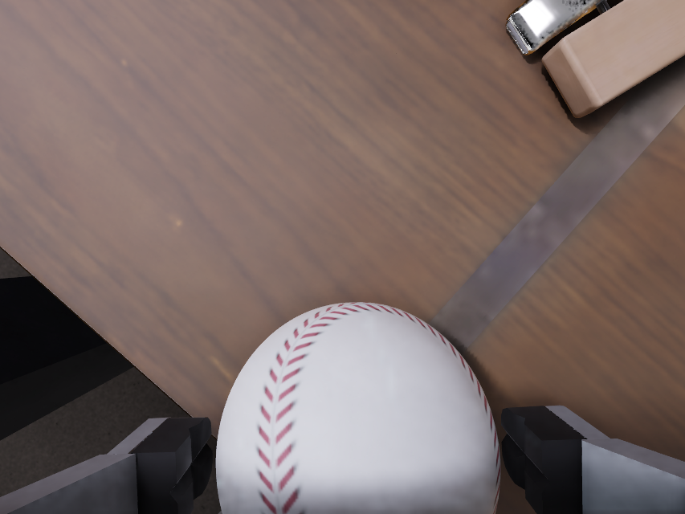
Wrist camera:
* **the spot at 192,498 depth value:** 2.9 in
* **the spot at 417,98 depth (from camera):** 4.9 in
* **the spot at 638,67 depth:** 4.3 in
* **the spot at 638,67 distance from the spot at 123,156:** 7.5 in
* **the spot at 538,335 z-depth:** 4.9 in
